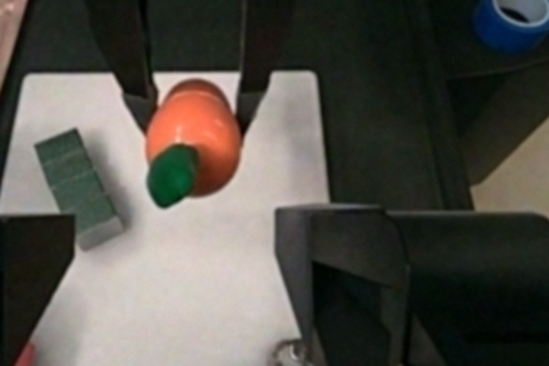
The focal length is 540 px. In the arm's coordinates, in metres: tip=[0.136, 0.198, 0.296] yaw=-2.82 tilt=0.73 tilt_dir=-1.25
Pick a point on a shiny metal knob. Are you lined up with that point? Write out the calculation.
Shiny metal knob: pixel (281, 365)
Spot straight below the gripper: (209, 355)
Offset right in the picture: about 0.050 m
Offset up in the picture: about -0.009 m
Picture right, in the arm's axes = (cos(yaw), sin(yaw)) = (cos(-2.82), sin(-2.82)) = (-0.949, -0.316)
Picture up, in the arm's axes = (-sin(yaw), cos(yaw)) = (0.316, -0.949)
Move = offset right * picture right + offset up * picture up = 0.050 * (-0.949, -0.316) + (-0.009) * (0.316, -0.949) = (-0.050, -0.007) m
Target = tip + move = (0.136, 0.198) + (-0.050, -0.007) = (0.086, 0.191) m
Distance to move = sqrt((-0.050)^2 + (-0.007)^2) = 0.050 m
Lined up (within 0.02 m)? 0.050 >= 0.02, so no
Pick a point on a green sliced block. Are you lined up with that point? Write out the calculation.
Green sliced block: pixel (96, 222)
Spot straight below the gripper: (209, 355)
Offset right in the picture: about -0.084 m
Offset up in the picture: about 0.087 m
Picture right, in the arm's axes = (cos(yaw), sin(yaw)) = (cos(-2.82), sin(-2.82)) = (-0.949, -0.316)
Picture up, in the arm's axes = (-sin(yaw), cos(yaw)) = (0.316, -0.949)
Move = offset right * picture right + offset up * picture up = -0.084 * (-0.949, -0.316) + 0.087 * (0.316, -0.949) = (0.107, -0.056) m
Target = tip + move = (0.136, 0.198) + (0.107, -0.056) = (0.243, 0.142) m
Distance to move = sqrt(0.107^2 + (-0.056)^2) = 0.121 m
Lined up (within 0.02 m)? 0.121 >= 0.02, so no
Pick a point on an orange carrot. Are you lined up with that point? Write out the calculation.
Orange carrot: pixel (205, 133)
Spot straight below the gripper: (209, 355)
Offset right in the picture: about 0.005 m
Offset up in the picture: about 0.050 m
Picture right, in the arm's axes = (cos(yaw), sin(yaw)) = (cos(-2.82), sin(-2.82)) = (-0.949, -0.316)
Picture up, in the arm's axes = (-sin(yaw), cos(yaw)) = (0.316, -0.949)
Move = offset right * picture right + offset up * picture up = 0.005 * (-0.949, -0.316) + 0.050 * (0.316, -0.949) = (0.011, -0.049) m
Target = tip + move = (0.136, 0.198) + (0.011, -0.049) = (0.147, 0.149) m
Distance to move = sqrt(0.011^2 + (-0.049)^2) = 0.050 m
Lined up (within 0.02 m)? 0.050 >= 0.02, so no
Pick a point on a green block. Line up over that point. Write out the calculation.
Green block: pixel (82, 162)
Spot straight below the gripper: (209, 355)
Offset right in the picture: about -0.100 m
Offset up in the picture: about 0.137 m
Picture right, in the arm's axes = (cos(yaw), sin(yaw)) = (cos(-2.82), sin(-2.82)) = (-0.949, -0.316)
Picture up, in the arm's axes = (-sin(yaw), cos(yaw)) = (0.316, -0.949)
Move = offset right * picture right + offset up * picture up = -0.100 * (-0.949, -0.316) + 0.137 * (0.316, -0.949) = (0.138, -0.098) m
Target = tip + move = (0.136, 0.198) + (0.138, -0.098) = (0.274, 0.100) m
Distance to move = sqrt(0.138^2 + (-0.098)^2) = 0.169 m
Lined up to begin with (within 0.02 m)? 0.169 >= 0.02, so no
